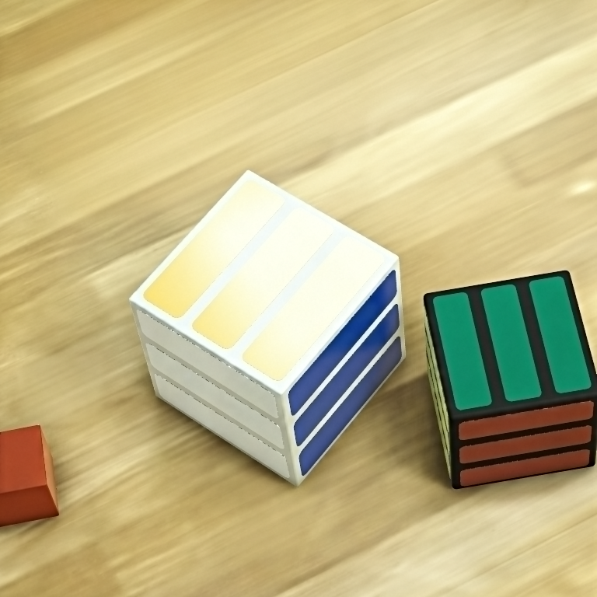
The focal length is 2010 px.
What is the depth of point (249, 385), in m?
0.698
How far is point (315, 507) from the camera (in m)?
0.740
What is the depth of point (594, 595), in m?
0.712
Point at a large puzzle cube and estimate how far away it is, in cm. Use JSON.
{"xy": [219, 347], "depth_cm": 69.9}
